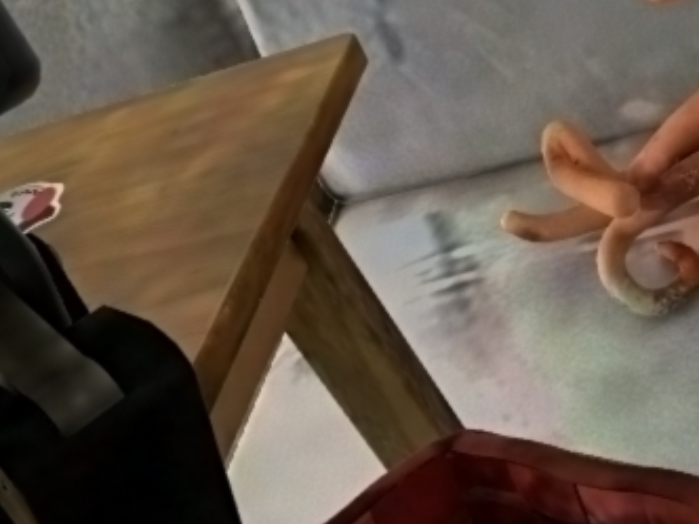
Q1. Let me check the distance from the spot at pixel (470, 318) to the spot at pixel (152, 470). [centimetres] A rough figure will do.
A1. 118

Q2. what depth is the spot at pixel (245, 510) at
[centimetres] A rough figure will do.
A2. 132

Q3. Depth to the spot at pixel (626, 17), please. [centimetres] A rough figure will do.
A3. 136

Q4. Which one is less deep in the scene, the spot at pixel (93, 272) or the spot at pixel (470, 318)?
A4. spot at pixel (93, 272)

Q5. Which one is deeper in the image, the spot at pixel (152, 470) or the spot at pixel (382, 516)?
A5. spot at pixel (382, 516)

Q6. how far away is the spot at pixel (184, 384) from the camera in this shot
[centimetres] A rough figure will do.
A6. 17

